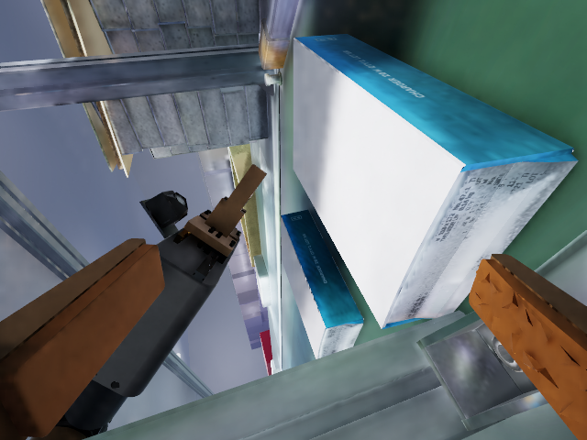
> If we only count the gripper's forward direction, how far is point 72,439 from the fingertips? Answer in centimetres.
7.7 centimetres forward.
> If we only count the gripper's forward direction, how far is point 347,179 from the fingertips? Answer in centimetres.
10.1 centimetres forward.
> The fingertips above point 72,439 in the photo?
Yes.
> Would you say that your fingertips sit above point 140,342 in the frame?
Yes.
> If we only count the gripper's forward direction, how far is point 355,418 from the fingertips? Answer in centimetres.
2.4 centimetres forward.
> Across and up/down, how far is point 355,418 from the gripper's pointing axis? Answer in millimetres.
It's 21 millimetres right and 87 millimetres down.
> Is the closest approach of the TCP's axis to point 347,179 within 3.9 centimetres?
yes
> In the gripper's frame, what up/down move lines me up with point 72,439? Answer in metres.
The gripper should go 0.214 metres down.
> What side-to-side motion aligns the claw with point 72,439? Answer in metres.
Just about 0.188 metres left.
